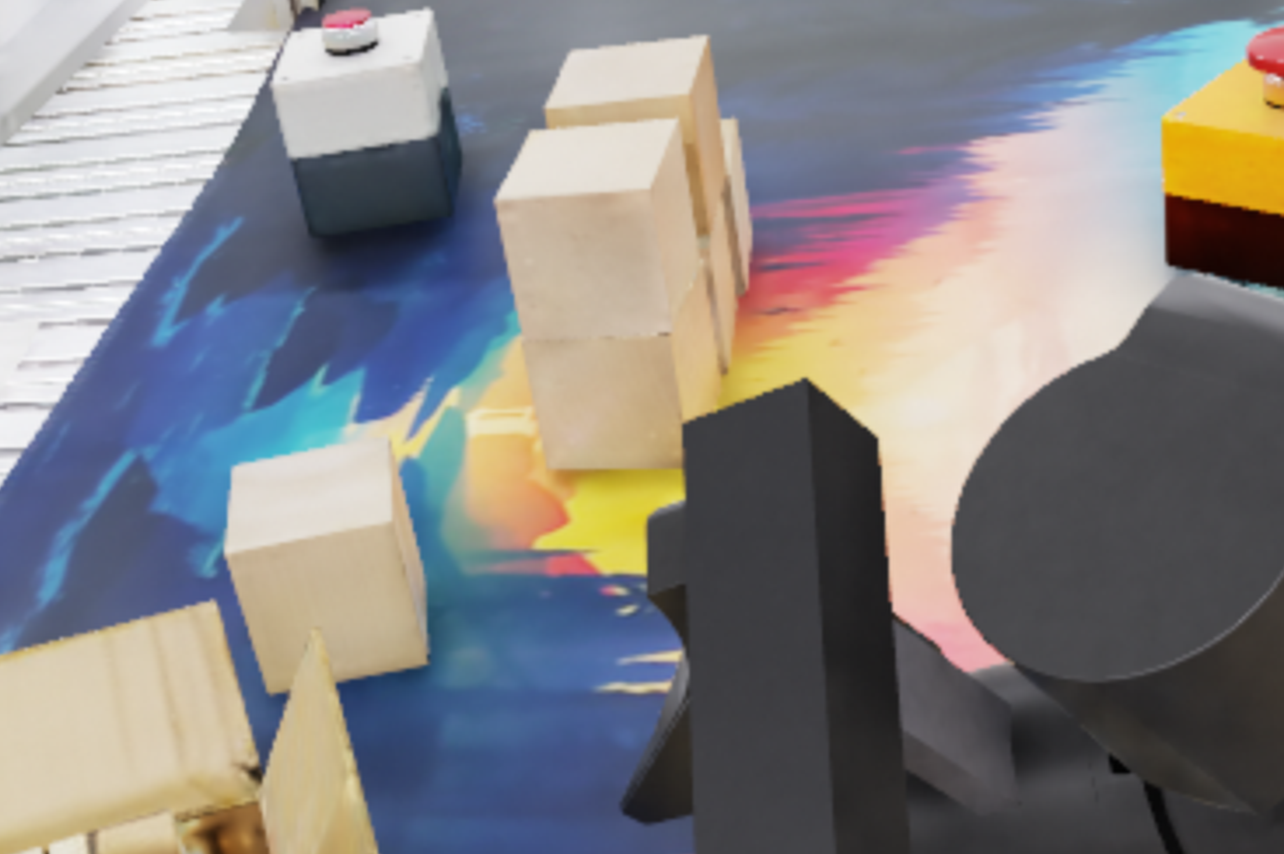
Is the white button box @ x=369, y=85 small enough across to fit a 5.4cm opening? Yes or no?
no

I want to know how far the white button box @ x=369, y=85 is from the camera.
approx. 100.5cm

